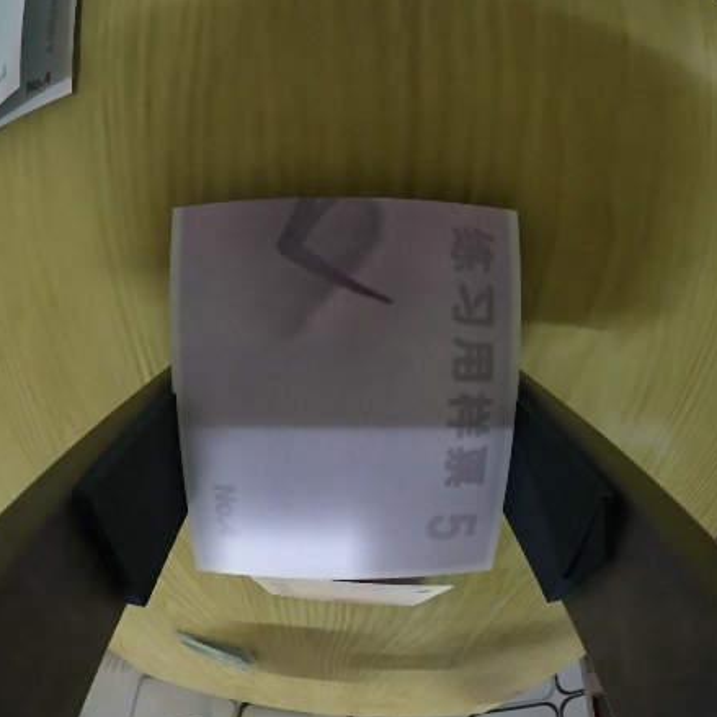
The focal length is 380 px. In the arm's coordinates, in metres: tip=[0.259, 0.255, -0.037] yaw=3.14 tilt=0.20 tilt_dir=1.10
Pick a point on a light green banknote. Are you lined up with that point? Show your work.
Light green banknote: pixel (51, 75)
Where the gripper would land: (351, 352)
Error right in the image ≈ -0.082 m
Error up in the image ≈ 0.087 m
Image right, in the arm's axes = (cos(yaw), sin(yaw)) = (cos(3.14), sin(3.14)) = (-1.000, 0.002)
Image up, in the arm's axes = (-sin(yaw), cos(yaw)) = (-0.002, -1.000)
Move = error right × image right + error up × image up = -0.082 × (-1.000, 0.002) + 0.087 × (-0.002, -1.000) = (0.082, -0.087) m
New position = tip + move = (0.259, 0.255) + (0.082, -0.087) = (0.341, 0.168) m
Length of the move = √(0.082² + (-0.087)²) = 0.120 m
Lined up (within 0.02 m)? 0.120 ≥ 0.02, so no
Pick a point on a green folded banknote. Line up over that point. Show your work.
Green folded banknote: pixel (234, 652)
Where the gripper would land: (351, 352)
Error right in the image ≈ -0.089 m
Error up in the image ≈ -0.283 m
Image right, in the arm's axes = (cos(yaw), sin(yaw)) = (cos(3.14), sin(3.14)) = (-1.000, 0.002)
Image up, in the arm's axes = (-sin(yaw), cos(yaw)) = (-0.002, -1.000)
Move = error right × image right + error up × image up = -0.089 × (-1.000, 0.002) + (-0.283) × (-0.002, -1.000) = (0.090, 0.283) m
New position = tip + move = (0.259, 0.255) + (0.090, 0.283) = (0.349, 0.538) m
Length of the move = √(0.090² + 0.283²) = 0.297 m
Lined up before the move (within 0.02 m)? 0.297 ≥ 0.02, so no
